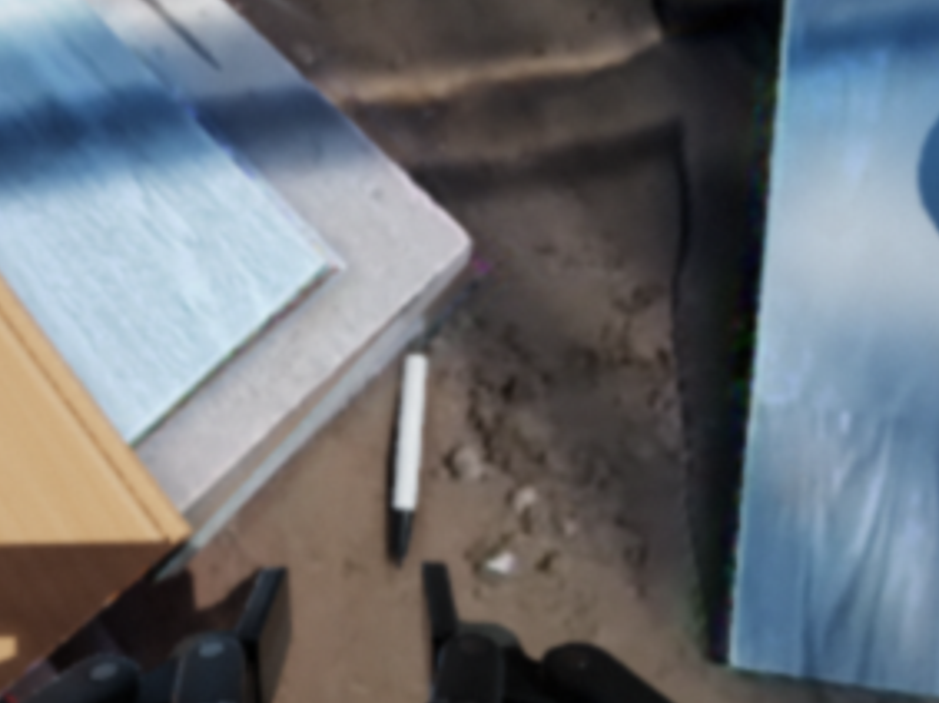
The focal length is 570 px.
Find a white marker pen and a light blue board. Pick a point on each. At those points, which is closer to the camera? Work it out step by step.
White marker pen: at (406, 509), depth ≈ 29.0 cm
Light blue board: at (87, 227), depth ≈ 24.6 cm
Depths: 24.6 < 29.0
Closer to the camera: light blue board
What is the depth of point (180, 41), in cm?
27.0
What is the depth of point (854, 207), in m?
0.254
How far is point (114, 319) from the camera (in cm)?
24.1
